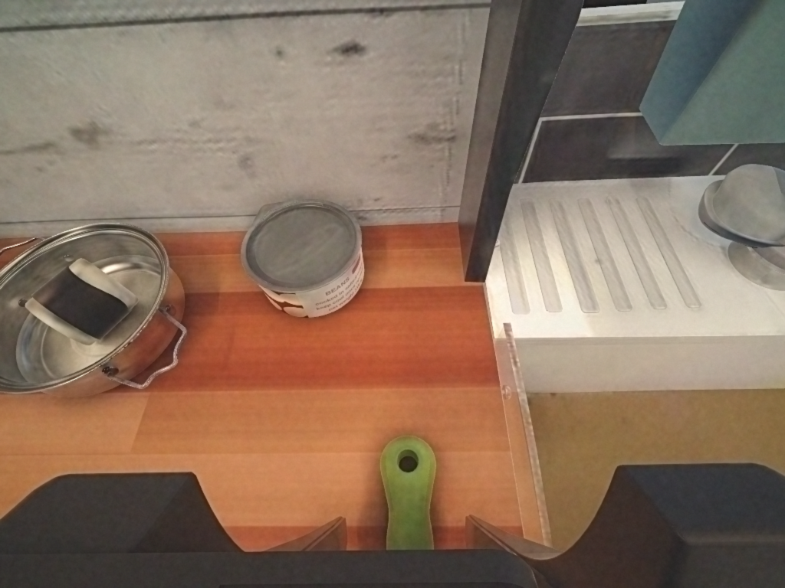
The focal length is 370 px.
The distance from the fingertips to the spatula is 1.3 centimeters.
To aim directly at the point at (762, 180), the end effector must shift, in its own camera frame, up.
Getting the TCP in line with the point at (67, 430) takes 16.5 centimeters to the left and 0.7 centimeters up.
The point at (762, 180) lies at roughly 19.4 centimeters from the camera.
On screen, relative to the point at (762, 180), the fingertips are lower.
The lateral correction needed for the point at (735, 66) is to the right.
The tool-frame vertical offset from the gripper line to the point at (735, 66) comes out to 16.9 centimeters up.
